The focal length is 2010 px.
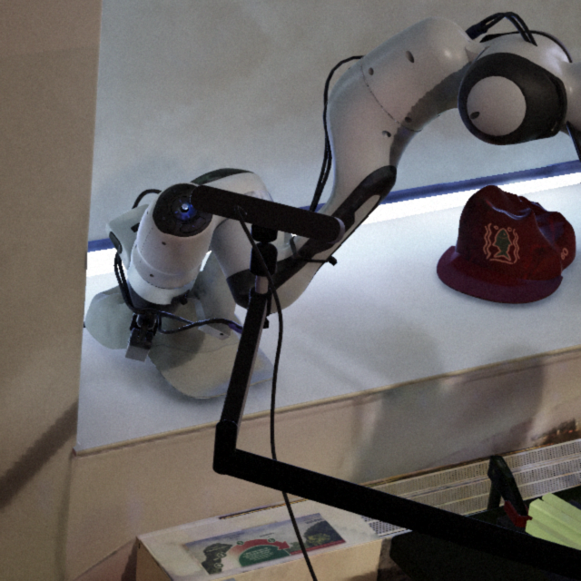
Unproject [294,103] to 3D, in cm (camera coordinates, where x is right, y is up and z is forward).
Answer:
(0.6, 27.1, 291.6)

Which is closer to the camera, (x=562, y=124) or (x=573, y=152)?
(x=562, y=124)

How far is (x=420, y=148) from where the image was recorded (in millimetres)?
3077

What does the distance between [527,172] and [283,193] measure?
0.442m

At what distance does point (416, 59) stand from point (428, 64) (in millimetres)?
16

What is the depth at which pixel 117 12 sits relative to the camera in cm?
272.8

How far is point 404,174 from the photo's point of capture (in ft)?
10.149

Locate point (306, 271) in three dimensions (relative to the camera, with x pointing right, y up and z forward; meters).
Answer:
(0.019, 0.022, 2.414)

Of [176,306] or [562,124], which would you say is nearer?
[562,124]

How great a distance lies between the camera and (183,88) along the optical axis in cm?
282.7

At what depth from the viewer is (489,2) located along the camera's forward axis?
2.965 meters

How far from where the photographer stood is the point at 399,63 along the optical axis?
229.8 centimetres

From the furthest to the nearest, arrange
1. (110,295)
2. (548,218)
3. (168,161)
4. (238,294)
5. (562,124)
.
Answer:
(548,218) > (168,161) > (110,295) > (238,294) > (562,124)

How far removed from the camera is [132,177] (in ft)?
9.395

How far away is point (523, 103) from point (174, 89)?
74.8 centimetres

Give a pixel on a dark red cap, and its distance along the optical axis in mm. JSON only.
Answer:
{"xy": [518, 260], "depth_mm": 3016}

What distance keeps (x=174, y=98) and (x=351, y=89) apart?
55.1 centimetres

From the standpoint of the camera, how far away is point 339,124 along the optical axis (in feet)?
7.687
